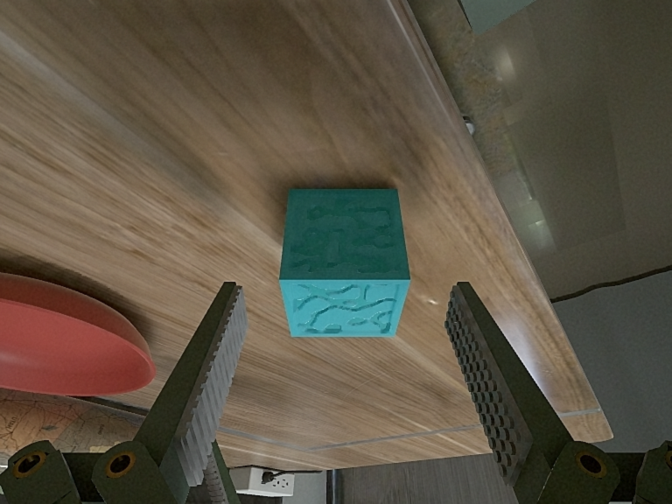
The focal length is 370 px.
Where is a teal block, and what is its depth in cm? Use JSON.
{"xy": [334, 297], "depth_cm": 15.5}
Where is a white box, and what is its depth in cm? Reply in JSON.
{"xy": [251, 478], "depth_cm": 78.6}
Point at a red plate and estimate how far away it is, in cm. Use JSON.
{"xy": [40, 357], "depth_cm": 31.4}
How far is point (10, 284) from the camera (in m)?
0.207
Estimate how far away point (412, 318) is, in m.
0.275
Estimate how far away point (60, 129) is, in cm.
14.8
